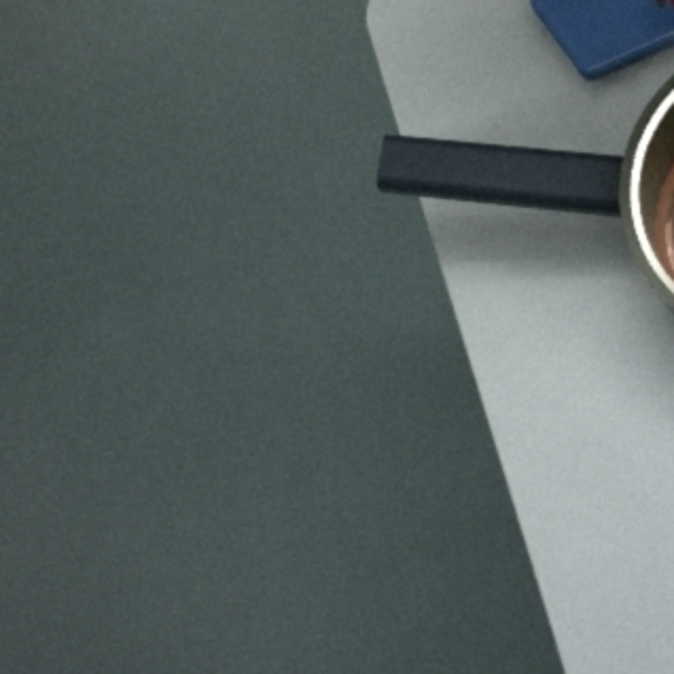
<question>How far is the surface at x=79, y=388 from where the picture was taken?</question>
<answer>1.63 meters.</answer>
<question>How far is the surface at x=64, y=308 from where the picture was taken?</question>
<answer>1.66 meters.</answer>
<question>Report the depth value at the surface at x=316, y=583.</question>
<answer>1.46 meters.</answer>
